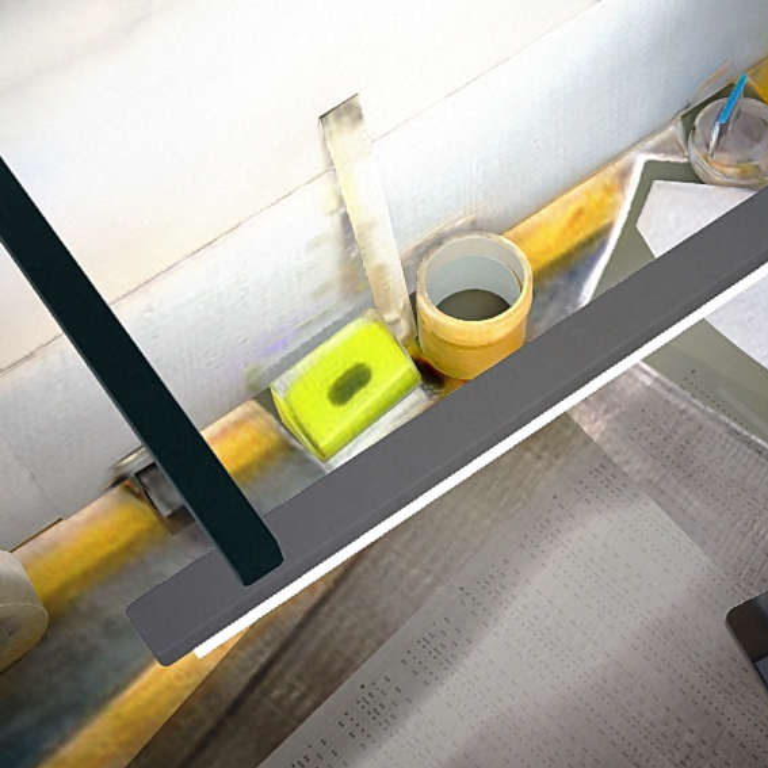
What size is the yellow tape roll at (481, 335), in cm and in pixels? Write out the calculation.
Actual span ~ 8.6 cm
Edges: (416, 289), (532, 289)
Apparent span = 532 - 416 = 116 px
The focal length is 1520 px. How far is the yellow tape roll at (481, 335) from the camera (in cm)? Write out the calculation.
Depth = focal length * actual span / apparent span = 1520 * 8.6 / 116 = 112.7 cm
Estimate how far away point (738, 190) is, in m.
1.242
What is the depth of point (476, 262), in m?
1.176
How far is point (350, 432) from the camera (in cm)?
112.4
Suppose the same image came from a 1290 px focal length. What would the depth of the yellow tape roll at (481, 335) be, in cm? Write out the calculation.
Depth = focal length * actual span / apparent span = 1290 * 8.6 / 116 = 95.6 cm
